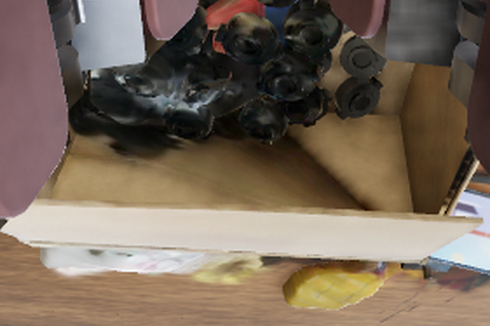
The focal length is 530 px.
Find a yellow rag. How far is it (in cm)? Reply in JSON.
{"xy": [333, 283], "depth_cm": 68.7}
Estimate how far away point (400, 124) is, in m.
0.454
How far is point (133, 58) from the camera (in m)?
0.111
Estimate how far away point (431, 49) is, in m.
0.107
